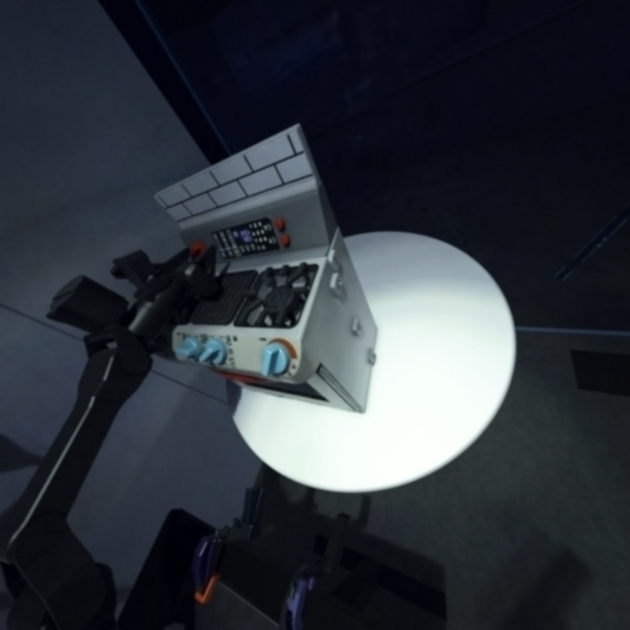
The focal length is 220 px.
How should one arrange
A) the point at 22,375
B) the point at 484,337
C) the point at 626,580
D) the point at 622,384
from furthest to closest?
the point at 622,384 → the point at 626,580 → the point at 22,375 → the point at 484,337

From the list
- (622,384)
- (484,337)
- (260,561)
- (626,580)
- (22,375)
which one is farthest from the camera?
(622,384)

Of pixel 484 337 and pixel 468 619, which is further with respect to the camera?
pixel 468 619

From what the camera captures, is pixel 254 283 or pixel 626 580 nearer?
pixel 254 283

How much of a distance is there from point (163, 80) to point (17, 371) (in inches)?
48.12

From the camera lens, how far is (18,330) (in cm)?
65.3

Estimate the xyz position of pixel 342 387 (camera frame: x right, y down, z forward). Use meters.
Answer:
(0.052, 0.135, 0.408)

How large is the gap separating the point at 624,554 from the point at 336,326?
5.128 feet

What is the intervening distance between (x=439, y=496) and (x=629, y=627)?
2.011 feet

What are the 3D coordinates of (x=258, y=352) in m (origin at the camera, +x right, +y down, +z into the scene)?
(-0.081, 0.053, 0.314)

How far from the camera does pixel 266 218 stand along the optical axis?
0.393m

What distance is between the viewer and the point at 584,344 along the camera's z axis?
1.275 m

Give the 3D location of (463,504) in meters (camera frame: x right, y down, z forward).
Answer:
(0.744, 0.947, 1.102)

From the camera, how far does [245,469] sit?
147.0cm

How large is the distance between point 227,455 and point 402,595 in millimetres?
1051

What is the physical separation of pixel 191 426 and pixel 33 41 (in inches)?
57.84

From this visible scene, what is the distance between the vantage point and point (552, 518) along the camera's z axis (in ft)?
3.195

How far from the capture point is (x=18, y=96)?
0.630 metres

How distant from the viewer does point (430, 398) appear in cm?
50.2

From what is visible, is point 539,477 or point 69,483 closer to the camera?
point 69,483

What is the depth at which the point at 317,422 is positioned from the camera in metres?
0.571

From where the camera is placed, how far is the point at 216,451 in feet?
4.161

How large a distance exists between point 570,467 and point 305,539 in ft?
4.588
